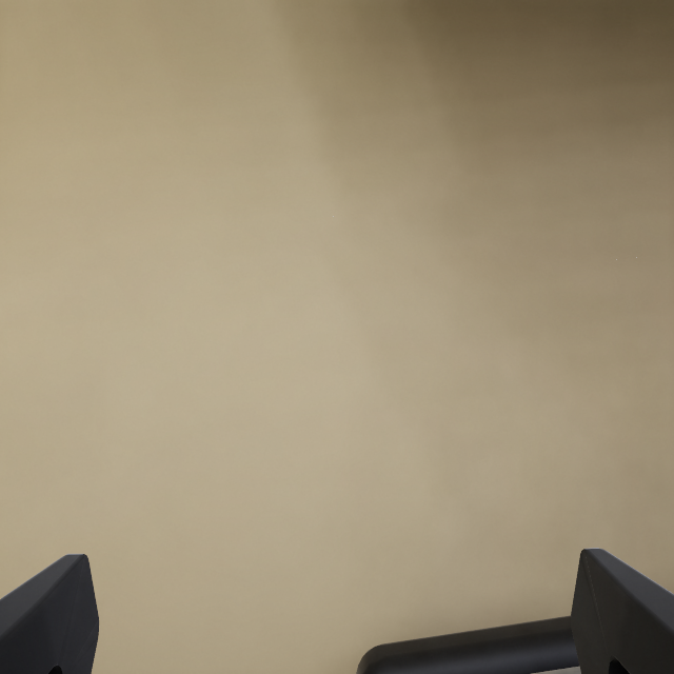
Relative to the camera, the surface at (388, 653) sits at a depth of 0.594m.
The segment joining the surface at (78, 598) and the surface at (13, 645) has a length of 0.021m.
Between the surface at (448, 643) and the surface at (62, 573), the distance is 0.549m.
